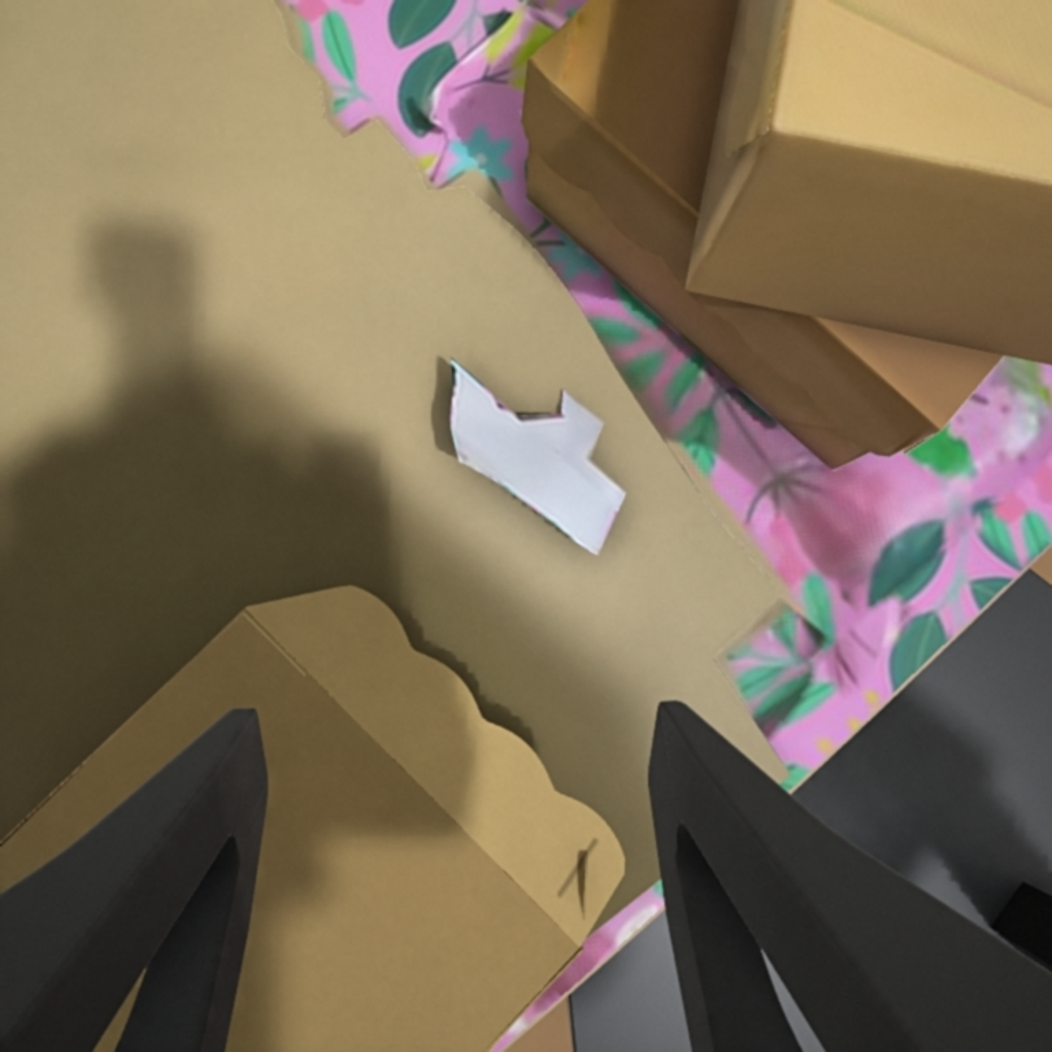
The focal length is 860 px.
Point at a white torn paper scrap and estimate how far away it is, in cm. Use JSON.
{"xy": [510, 455], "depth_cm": 26.3}
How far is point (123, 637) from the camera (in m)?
0.273
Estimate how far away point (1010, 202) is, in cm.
15.1
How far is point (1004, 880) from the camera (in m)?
0.751
